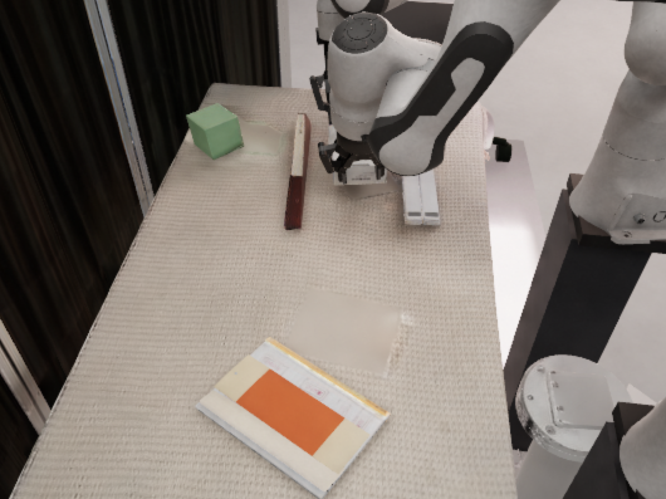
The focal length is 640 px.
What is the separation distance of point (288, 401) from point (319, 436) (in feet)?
0.217

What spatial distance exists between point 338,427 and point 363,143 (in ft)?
1.361

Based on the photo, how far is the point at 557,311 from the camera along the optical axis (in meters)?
1.207

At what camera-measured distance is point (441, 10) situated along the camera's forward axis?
7.541 ft

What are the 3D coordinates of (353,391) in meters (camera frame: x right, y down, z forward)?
(0.028, 0.189, 0.848)

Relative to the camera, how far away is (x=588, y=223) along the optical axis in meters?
1.074

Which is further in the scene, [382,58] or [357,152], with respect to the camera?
[357,152]

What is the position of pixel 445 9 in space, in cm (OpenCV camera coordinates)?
(40.3, -85.9, 230.7)

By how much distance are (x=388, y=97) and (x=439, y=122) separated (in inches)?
3.89

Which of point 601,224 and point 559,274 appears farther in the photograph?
point 559,274

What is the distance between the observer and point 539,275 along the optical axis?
1.288 metres

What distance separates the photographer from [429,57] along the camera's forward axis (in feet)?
2.680

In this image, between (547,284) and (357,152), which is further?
(547,284)

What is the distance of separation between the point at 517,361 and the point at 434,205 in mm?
502

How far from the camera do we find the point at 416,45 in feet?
2.682

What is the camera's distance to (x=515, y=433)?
1.507 m

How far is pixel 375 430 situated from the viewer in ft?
2.644
